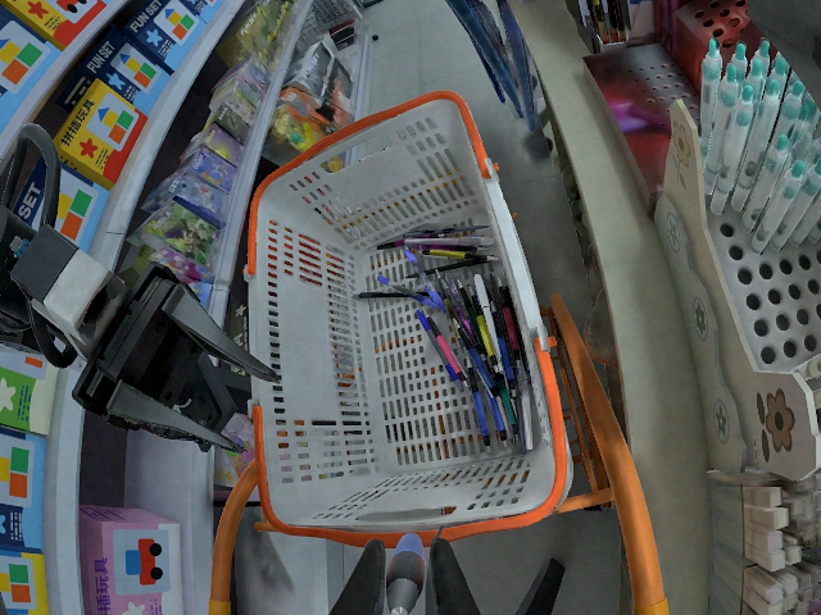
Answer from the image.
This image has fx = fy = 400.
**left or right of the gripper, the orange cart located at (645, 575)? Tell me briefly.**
Confirmed: right.

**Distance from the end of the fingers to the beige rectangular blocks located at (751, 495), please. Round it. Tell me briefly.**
My estimate: 9 inches.

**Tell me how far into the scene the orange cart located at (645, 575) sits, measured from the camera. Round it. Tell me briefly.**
That's 8 inches.

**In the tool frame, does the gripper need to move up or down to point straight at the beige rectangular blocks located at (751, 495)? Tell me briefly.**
It's down.

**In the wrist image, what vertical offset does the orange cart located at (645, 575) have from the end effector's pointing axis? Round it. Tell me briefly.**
About 6 inches down.

